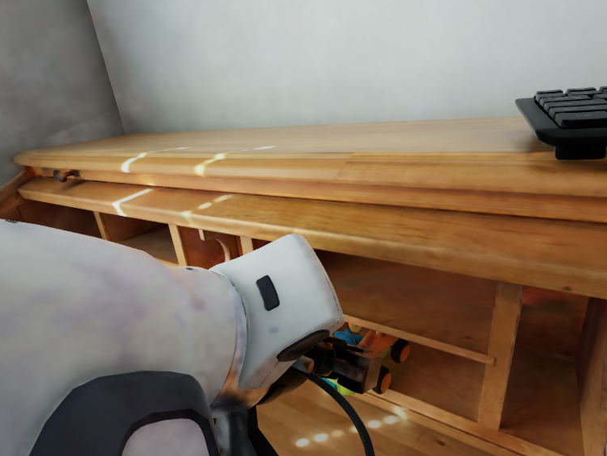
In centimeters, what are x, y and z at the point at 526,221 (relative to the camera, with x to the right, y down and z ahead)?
(13.9, -0.4, 21.1)

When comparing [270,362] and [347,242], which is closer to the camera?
[270,362]

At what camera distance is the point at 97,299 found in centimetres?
12.4

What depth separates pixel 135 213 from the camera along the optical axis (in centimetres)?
40.1

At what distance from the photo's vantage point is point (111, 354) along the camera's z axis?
0.12m

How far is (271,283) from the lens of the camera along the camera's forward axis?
19.7 cm

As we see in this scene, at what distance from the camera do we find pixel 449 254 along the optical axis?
8.37 inches

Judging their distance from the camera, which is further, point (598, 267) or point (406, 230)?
point (406, 230)

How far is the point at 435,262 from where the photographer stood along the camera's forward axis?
0.22m

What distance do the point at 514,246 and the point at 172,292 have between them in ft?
0.62

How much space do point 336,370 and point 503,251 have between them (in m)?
0.15

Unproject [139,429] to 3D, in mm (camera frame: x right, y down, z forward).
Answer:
(-53, 65, 110)

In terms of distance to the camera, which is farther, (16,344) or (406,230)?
(406,230)

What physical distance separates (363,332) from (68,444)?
1.090 feet

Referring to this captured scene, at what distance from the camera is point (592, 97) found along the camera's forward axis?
21.9cm

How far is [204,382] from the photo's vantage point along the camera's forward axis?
0.530ft
